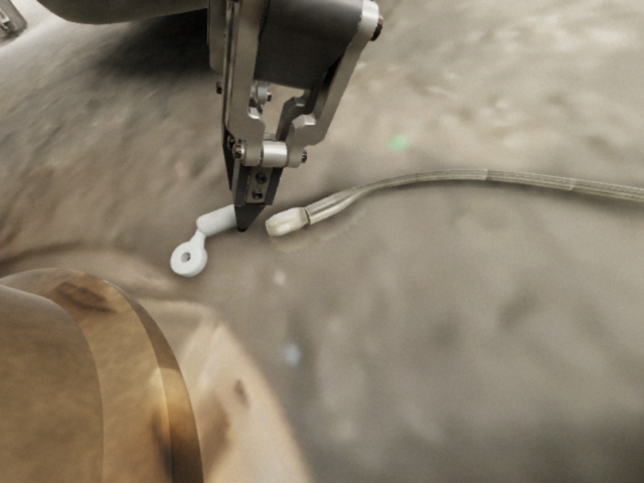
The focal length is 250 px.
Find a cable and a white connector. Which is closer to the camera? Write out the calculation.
Cable: pixel (296, 221), depth ≈ 14.9 cm
White connector: pixel (213, 218), depth ≈ 16.9 cm
Depths: 14.9 < 16.9
Closer: cable
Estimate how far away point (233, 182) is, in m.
0.125
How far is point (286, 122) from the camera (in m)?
0.101
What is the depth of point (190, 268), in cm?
16.0
